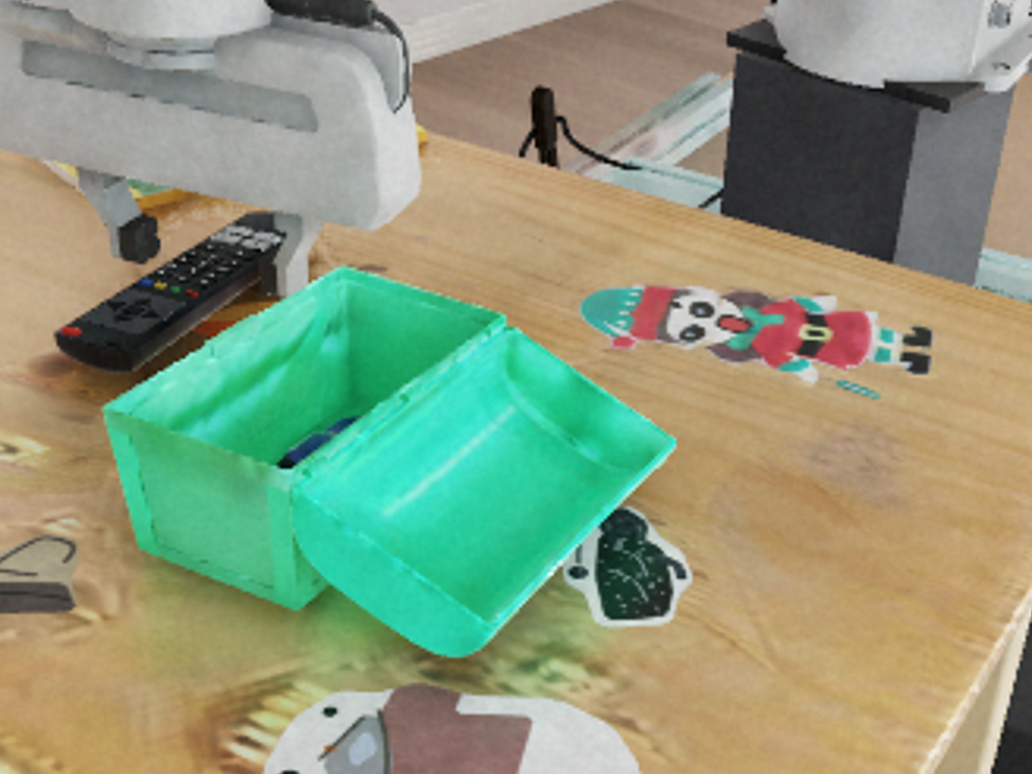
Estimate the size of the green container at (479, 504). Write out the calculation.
True size: about 16.6 cm
Opposite edges: (148, 378), (597, 527)
Size in the image = sqrt((597 - 148)^2 + (527 - 378)^2) = 473 px
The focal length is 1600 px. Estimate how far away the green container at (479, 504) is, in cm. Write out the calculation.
Distance = focal length * true size / size in the image = 1600 * 16.6 / 473 = 56.2 cm
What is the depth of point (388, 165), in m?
0.651
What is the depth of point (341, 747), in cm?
49.8
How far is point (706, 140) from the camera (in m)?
1.497
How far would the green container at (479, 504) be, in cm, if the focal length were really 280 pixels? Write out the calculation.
Distance = focal length * true size / size in the image = 280 * 16.6 / 473 = 9.8 cm
